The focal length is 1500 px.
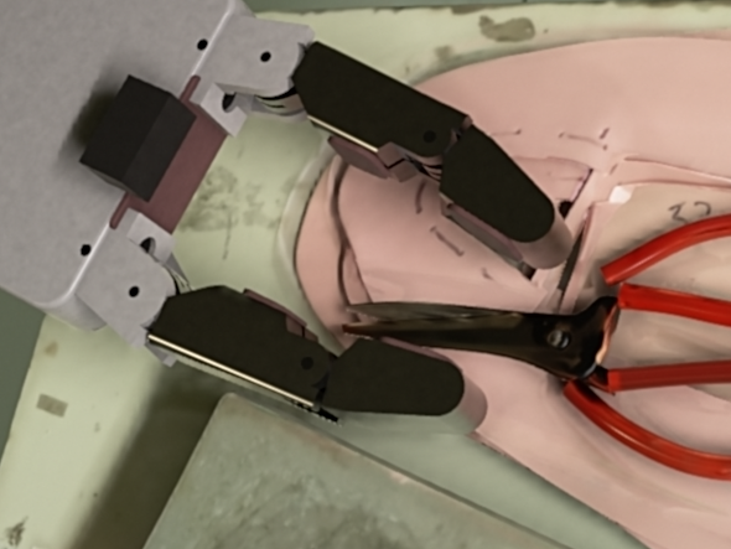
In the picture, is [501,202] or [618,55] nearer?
[501,202]

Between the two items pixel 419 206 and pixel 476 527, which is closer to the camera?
pixel 476 527

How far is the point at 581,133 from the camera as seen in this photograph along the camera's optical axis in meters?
0.60

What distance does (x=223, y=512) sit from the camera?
22.01 inches

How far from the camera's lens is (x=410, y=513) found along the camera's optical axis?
0.52 meters

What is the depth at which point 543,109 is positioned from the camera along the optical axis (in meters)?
0.61

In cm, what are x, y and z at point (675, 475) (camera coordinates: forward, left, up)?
(53.1, -10.9, -7.1)

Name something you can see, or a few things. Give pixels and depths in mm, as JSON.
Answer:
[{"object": "red-handled scissors", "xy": [537, 336], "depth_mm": 567}]

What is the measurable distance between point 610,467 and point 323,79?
0.608 ft

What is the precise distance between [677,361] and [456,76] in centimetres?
16.3

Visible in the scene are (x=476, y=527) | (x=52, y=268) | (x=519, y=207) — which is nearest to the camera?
(x=476, y=527)

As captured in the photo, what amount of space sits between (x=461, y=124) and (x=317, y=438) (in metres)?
0.13

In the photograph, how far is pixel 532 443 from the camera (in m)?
0.56

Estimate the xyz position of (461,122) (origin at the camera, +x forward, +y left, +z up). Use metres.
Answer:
(0.564, -0.036, 0.057)

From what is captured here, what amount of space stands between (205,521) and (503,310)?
0.14m

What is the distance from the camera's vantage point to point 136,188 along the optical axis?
23.06 inches

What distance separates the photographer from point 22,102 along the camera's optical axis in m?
0.63

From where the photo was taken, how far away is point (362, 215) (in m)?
0.63
